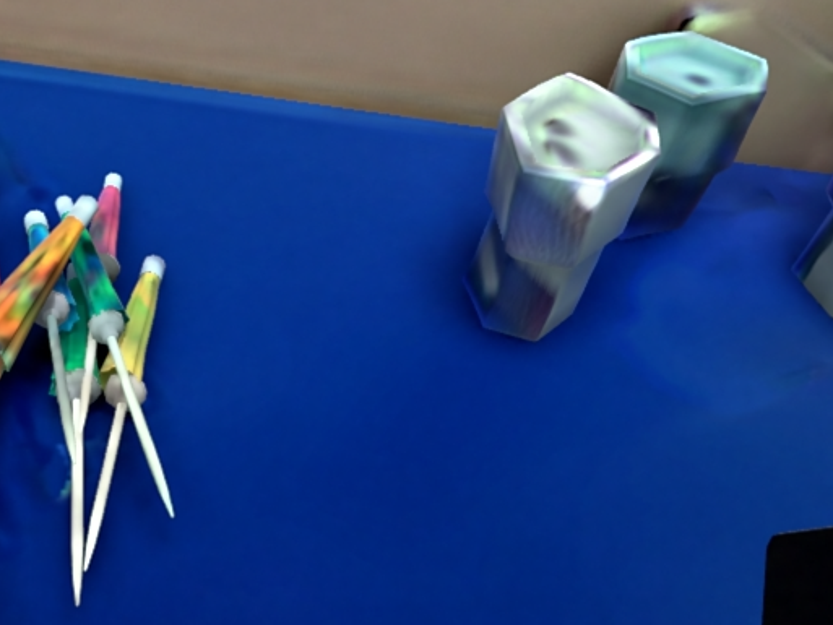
Along its longest axis, the silvery hexagonal block @ (551, 247) measures 3 inches.
The z-distance from the camera to the silvery hexagonal block @ (551, 247) is 9 inches.
